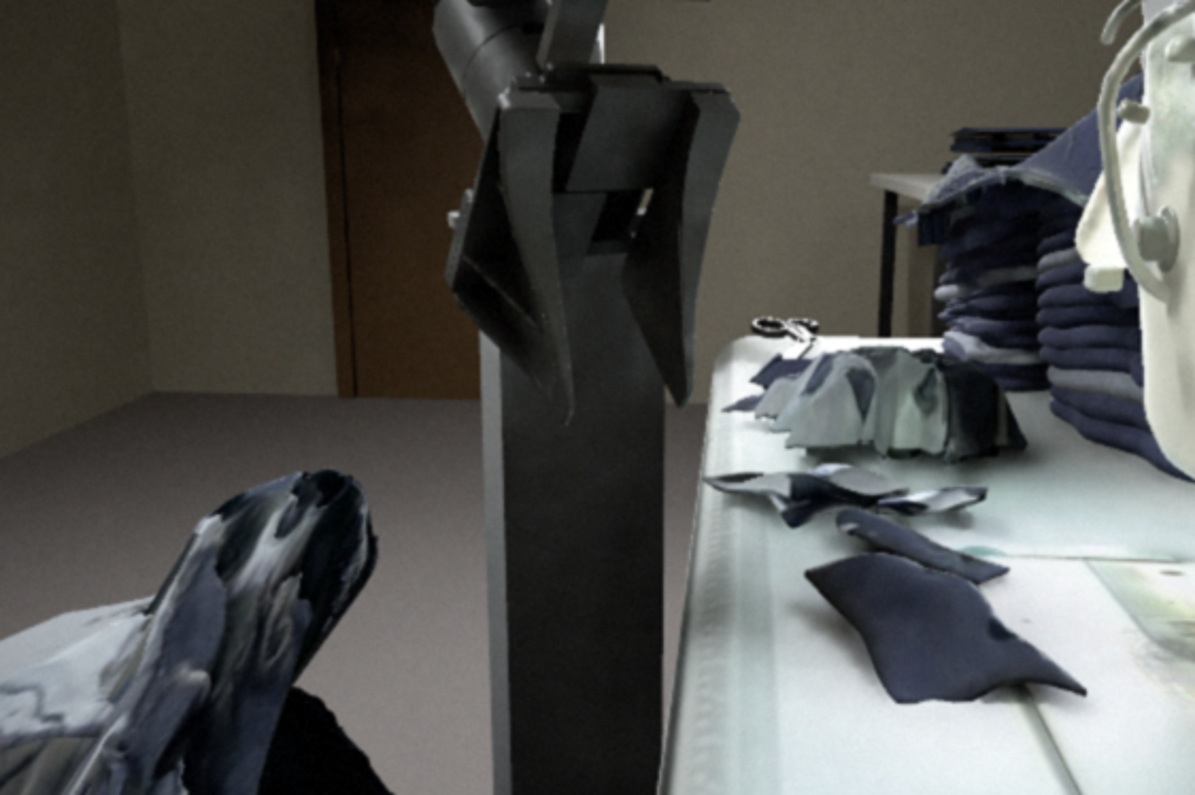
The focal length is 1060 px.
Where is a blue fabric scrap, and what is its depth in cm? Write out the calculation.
Position in the image: (860, 523)
Endpoints: (836, 514), (995, 578)
Size in pixels = √((995 - 836)² + (578 - 514)²) = 171 px
Real size ≈ 7.6 cm
Depth = focal length × real size / size in pixels = 1060 × 7.6 / 171 = 47.1 cm
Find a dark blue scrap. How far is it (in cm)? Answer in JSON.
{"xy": [960, 645], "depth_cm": 35.6}
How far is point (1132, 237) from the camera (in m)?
0.34
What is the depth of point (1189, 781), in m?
0.29
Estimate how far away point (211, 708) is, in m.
0.81
